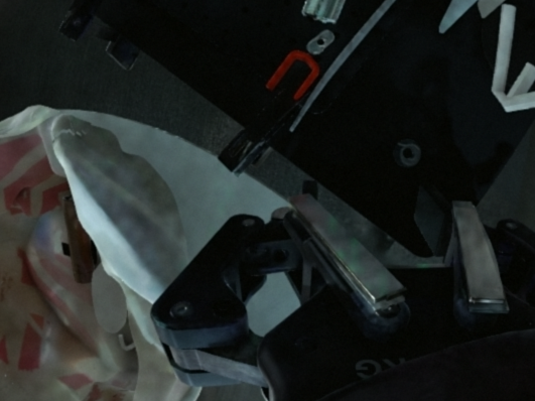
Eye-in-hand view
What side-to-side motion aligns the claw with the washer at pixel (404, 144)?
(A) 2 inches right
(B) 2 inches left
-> A
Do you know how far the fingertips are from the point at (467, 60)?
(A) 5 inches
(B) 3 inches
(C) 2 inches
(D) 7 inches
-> D
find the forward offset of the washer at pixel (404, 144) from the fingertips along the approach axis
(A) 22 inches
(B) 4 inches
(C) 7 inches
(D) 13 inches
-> B
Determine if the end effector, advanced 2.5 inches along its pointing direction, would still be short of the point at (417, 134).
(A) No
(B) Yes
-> B
